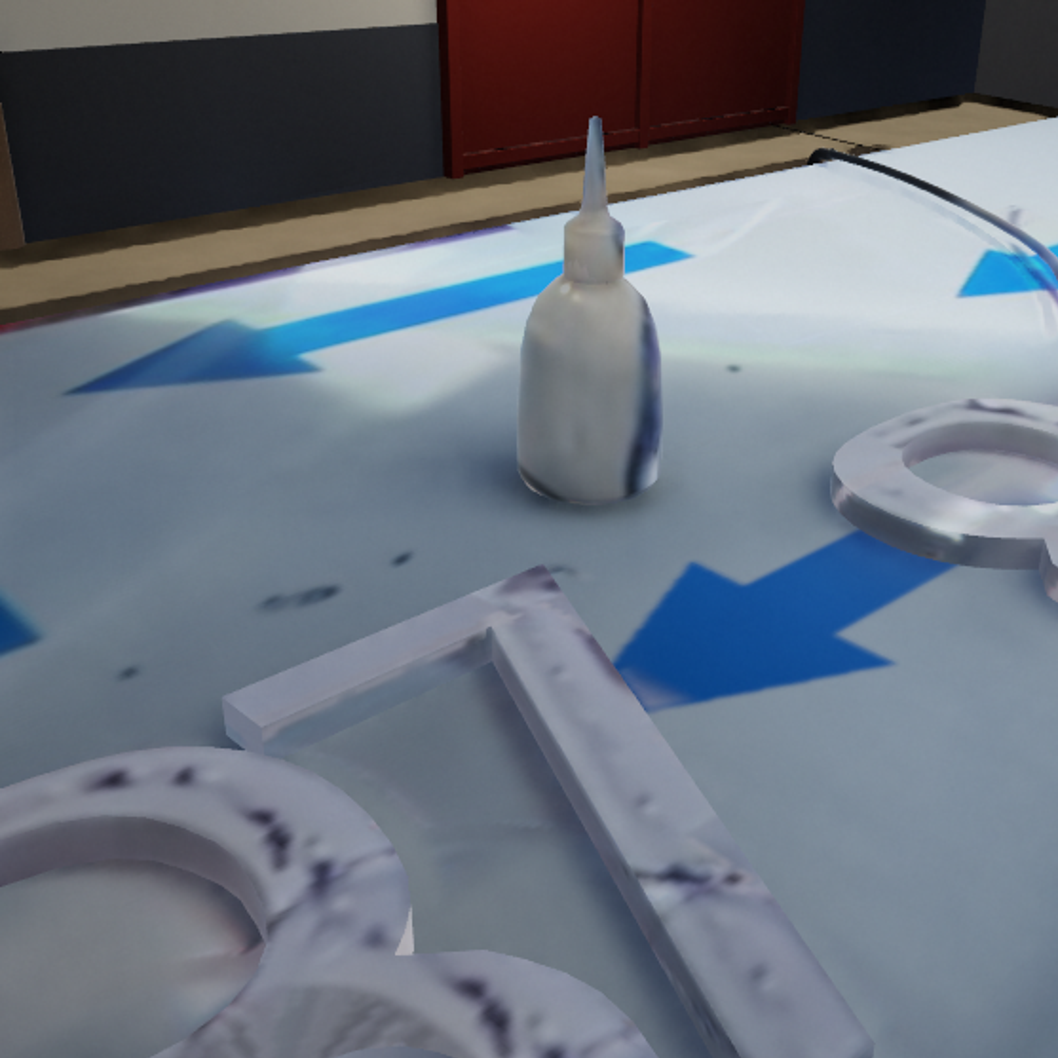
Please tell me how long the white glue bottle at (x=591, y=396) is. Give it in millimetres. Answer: 61 millimeters
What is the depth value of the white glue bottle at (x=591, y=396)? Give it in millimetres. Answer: 376 millimeters
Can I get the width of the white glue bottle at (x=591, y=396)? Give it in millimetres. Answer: 39 millimeters
